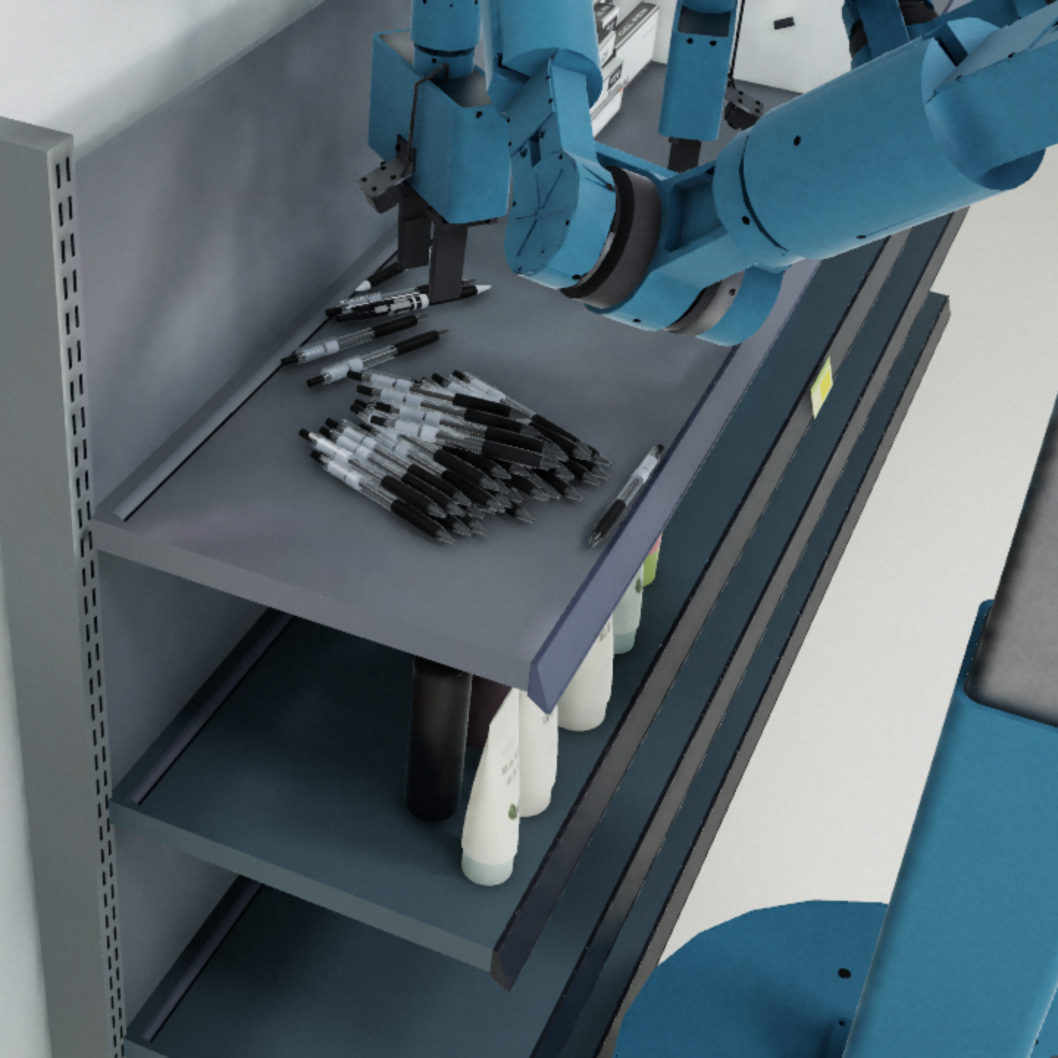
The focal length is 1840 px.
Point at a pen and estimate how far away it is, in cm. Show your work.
Pixel: (513, 451)
Edge pixels: (370, 419), (561, 466)
Apparent size = √((561 - 370)² + (466 - 419)²) = 197 px
Real size ≈ 14.1 cm
Depth = focal length × real size / apparent size = 1840 × 14.1 / 197 = 131.7 cm
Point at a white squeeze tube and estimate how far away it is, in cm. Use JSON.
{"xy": [487, 854], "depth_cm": 134.8}
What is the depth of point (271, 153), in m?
1.364
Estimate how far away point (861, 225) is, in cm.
89.0
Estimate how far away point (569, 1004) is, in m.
1.663
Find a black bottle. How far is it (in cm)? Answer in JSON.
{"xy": [429, 707], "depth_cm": 134.7}
